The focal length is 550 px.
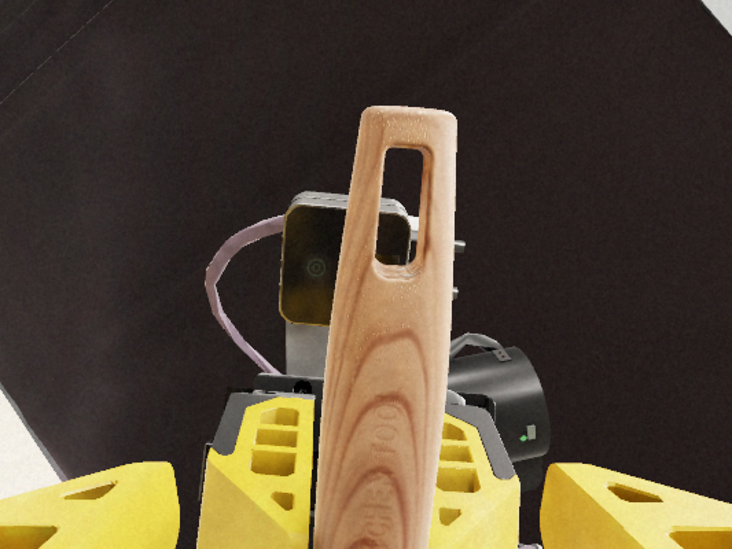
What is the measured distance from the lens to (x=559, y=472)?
0.080 metres

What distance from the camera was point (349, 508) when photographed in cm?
10.3

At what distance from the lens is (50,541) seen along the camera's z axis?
0.192 ft

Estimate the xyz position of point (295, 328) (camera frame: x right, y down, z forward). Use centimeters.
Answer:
(-2.7, 2.1, 21.0)

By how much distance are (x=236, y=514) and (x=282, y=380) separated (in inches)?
2.68

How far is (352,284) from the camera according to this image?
9.6 cm

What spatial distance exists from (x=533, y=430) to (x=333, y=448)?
188 millimetres

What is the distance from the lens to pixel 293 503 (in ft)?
0.394

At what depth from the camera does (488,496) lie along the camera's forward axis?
5.09 inches

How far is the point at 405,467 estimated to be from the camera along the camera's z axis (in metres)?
0.101

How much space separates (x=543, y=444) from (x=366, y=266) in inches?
8.35

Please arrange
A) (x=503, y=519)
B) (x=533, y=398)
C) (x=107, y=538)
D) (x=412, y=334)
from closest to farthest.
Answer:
(x=107, y=538)
(x=412, y=334)
(x=503, y=519)
(x=533, y=398)

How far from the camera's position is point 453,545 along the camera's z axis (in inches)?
4.44

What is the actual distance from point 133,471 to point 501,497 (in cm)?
8.6

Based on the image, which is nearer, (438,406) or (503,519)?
(438,406)

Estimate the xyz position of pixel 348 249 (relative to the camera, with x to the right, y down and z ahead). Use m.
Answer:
(-0.003, -0.004, 0.096)

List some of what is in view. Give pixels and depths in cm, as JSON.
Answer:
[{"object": "wooden handled utensil", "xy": [361, 470], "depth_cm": 10.1}]

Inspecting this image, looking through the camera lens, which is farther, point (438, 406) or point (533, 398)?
point (533, 398)
